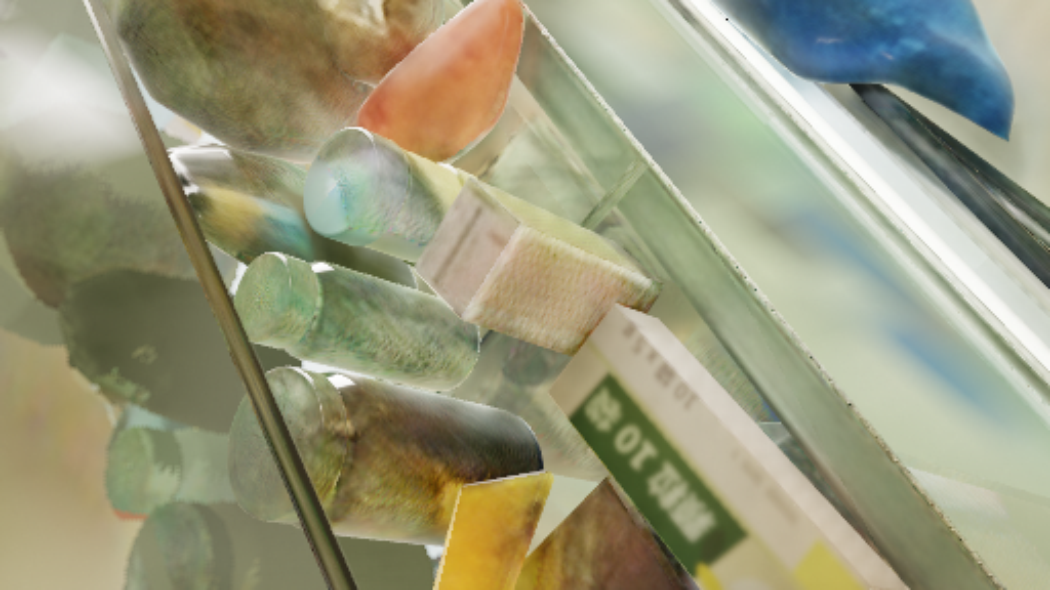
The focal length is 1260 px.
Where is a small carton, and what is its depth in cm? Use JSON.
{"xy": [536, 267], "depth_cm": 44.4}
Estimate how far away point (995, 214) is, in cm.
106.8
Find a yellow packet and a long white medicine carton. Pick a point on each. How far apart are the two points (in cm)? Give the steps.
Yellow packet: pixel (491, 545), depth ≈ 45.1 cm
Long white medicine carton: pixel (671, 472), depth ≈ 43.2 cm
Offset in the image plane ≈ 6.9 cm
Depth offset = 45.1 − 43.2 = 1.9 cm
Straight-line distance = √(offset in the image plane² + depth offset²) = √(6.9² + 1.9²) = 7.2 cm
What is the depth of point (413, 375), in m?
0.527
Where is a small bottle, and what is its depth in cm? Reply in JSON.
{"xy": [364, 308], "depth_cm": 49.5}
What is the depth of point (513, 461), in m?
0.490
